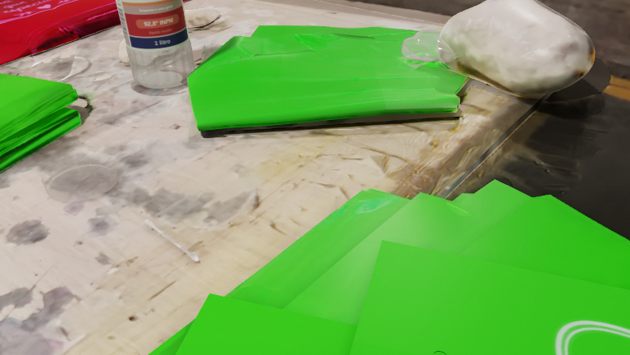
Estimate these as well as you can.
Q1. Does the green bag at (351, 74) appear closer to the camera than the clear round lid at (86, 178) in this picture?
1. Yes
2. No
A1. 2. No

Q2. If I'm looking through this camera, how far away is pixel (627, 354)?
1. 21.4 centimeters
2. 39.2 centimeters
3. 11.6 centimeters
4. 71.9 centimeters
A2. 2. 39.2 centimeters

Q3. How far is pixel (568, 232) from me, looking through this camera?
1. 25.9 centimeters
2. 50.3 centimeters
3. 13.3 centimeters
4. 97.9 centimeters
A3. 2. 50.3 centimeters

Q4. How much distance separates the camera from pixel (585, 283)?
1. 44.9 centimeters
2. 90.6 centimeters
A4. 1. 44.9 centimeters

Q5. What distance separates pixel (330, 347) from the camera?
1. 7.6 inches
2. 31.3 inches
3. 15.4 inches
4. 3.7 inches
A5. 3. 15.4 inches

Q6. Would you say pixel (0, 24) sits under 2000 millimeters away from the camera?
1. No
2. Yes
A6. 2. Yes

